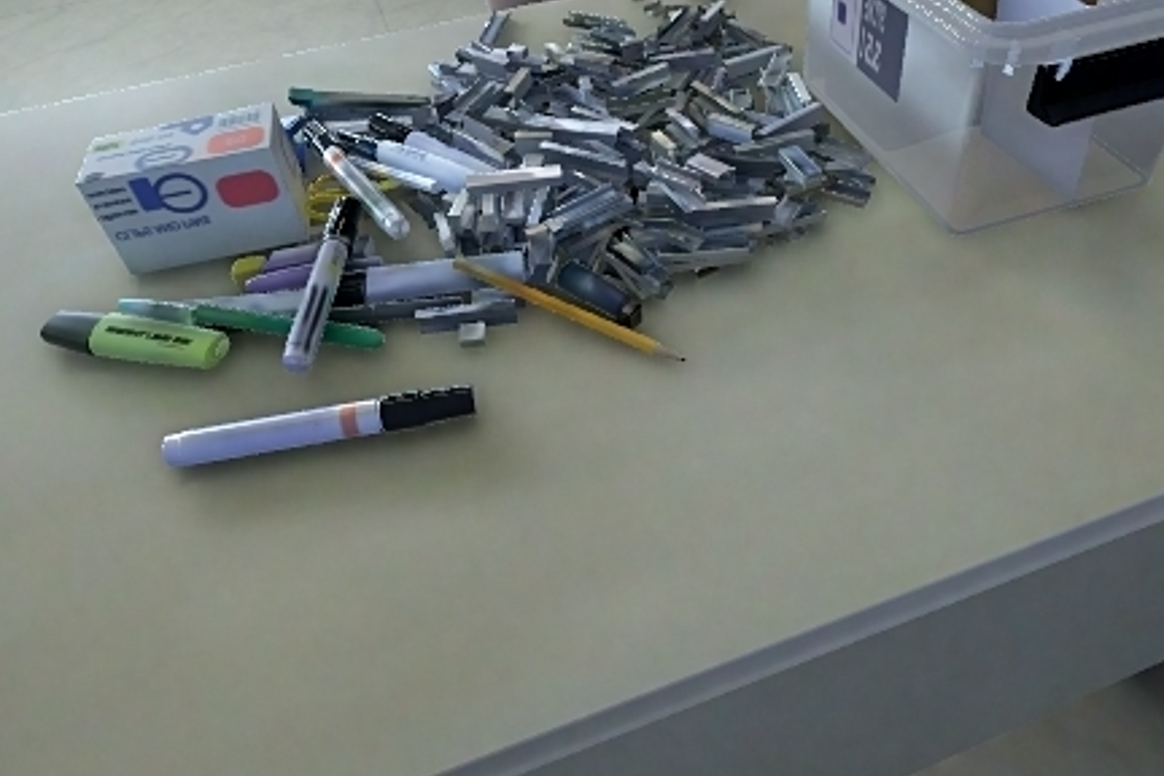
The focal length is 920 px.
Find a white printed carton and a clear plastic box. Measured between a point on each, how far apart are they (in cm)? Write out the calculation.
White printed carton: pixel (206, 181), depth ≈ 52.1 cm
Clear plastic box: pixel (1036, 101), depth ≈ 46.1 cm
Gap across the image ≈ 44.5 cm
Depth gap = 52.1 − 46.1 = 6.0 cm
Distance = √(gap across the image² + depth gap²) = √(44.5² + 6.0²) = 44.9 cm
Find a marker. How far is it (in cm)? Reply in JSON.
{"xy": [386, 284], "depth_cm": 51.2}
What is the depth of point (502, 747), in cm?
33.7
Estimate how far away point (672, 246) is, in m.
0.521
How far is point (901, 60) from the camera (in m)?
0.531
